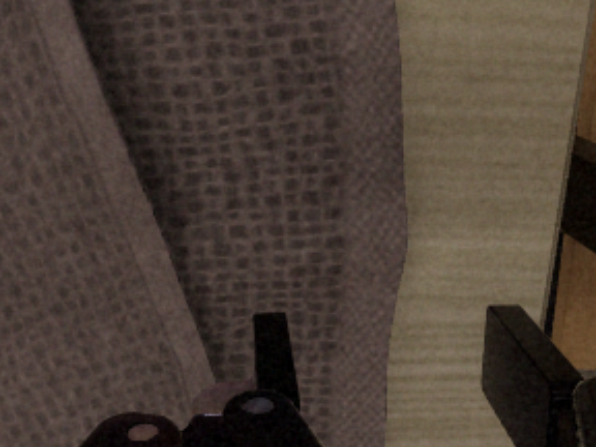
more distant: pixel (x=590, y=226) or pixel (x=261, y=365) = pixel (x=590, y=226)
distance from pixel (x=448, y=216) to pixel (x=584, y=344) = 93.2 cm
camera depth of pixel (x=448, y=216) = 19.9 cm
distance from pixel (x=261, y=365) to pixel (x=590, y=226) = 65.1 cm
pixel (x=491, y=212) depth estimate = 20.1 cm
